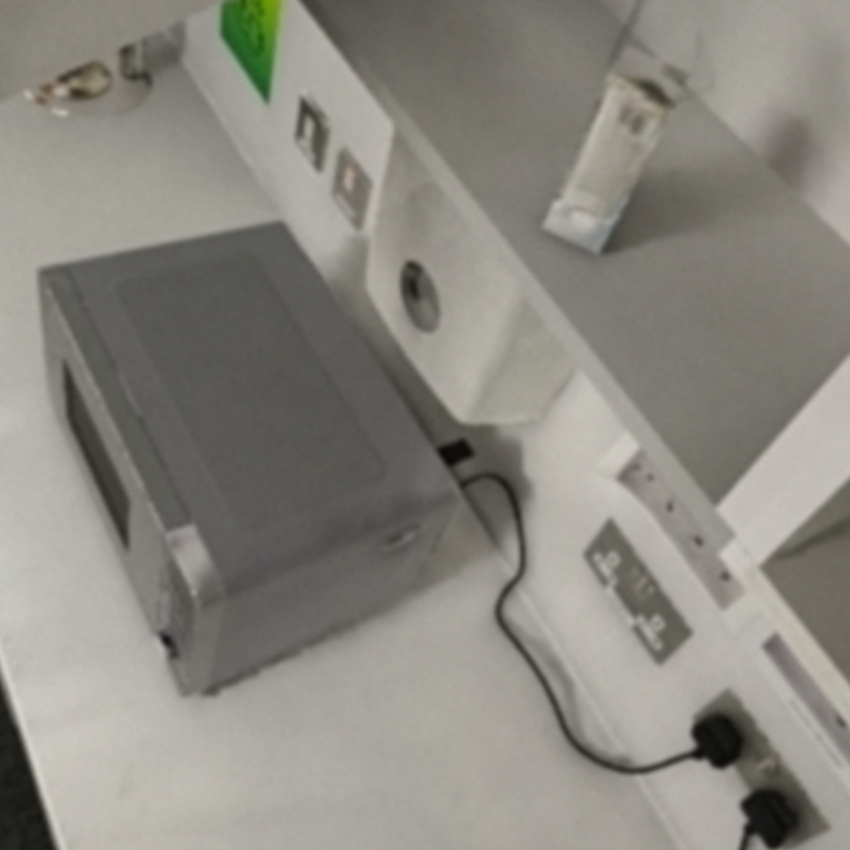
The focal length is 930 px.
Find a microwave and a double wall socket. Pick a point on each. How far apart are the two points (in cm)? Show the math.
Microwave: pixel (222, 361), depth ≈ 99.5 cm
Double wall socket: pixel (650, 630), depth ≈ 99.6 cm
Gap in the image plane ≈ 53.9 cm
Depth gap = 99.6 − 99.5 = 0.1 cm
Straight-line distance = √(gap in the image plane² + depth gap²) = √(53.9² + 0.1²) = 53.9 cm
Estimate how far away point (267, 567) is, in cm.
86.3
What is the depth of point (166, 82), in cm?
167.6
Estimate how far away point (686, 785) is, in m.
1.019
